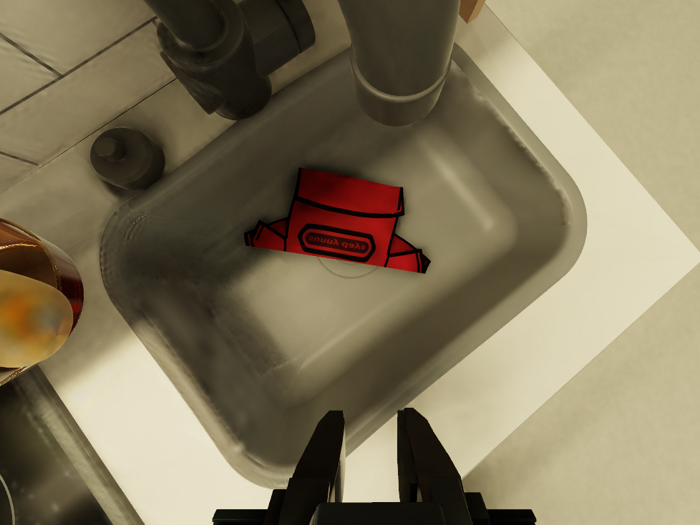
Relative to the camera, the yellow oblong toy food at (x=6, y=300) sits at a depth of 135 mm.
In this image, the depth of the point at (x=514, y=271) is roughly 195 mm.
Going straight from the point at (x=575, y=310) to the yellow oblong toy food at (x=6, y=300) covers 269 mm.
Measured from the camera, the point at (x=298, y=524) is 95 mm away.
